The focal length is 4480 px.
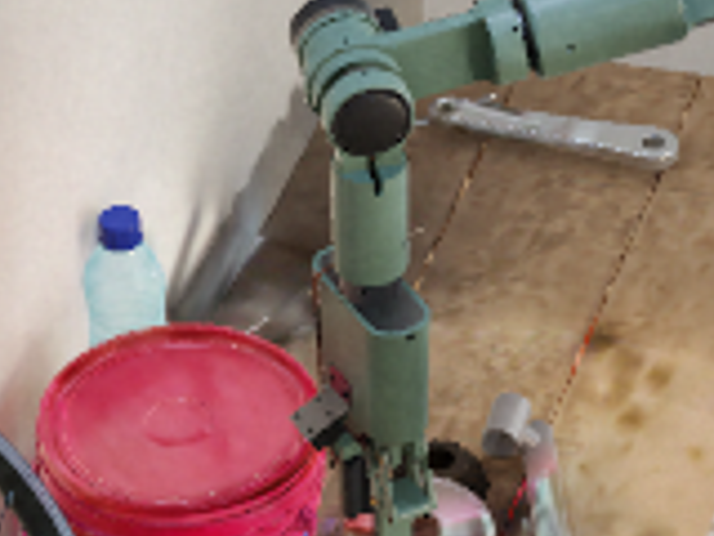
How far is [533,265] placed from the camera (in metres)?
3.453

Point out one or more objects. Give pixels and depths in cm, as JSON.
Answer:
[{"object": "red tub", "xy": [158, 390], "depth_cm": 304.6}]

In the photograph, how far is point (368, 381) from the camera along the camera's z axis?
9.258ft

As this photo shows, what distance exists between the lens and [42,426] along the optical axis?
9.876 feet

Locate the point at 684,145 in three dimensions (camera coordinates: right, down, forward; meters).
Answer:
(0.260, -0.097, 3.567)

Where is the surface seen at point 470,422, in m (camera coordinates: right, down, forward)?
(0.084, 0.114, 3.312)

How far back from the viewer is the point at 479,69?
9.105 ft

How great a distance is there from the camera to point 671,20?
2.758m

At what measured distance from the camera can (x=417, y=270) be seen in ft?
11.321

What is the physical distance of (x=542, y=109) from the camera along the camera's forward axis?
11.832 feet

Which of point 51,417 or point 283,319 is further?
point 283,319

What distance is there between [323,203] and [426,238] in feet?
0.303

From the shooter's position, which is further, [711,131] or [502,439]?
[711,131]

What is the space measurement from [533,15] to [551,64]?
0.033 metres

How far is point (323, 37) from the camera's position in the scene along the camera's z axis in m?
2.764

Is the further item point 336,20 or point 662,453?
point 662,453

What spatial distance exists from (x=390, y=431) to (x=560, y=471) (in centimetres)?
45.1

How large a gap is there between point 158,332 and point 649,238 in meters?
0.536
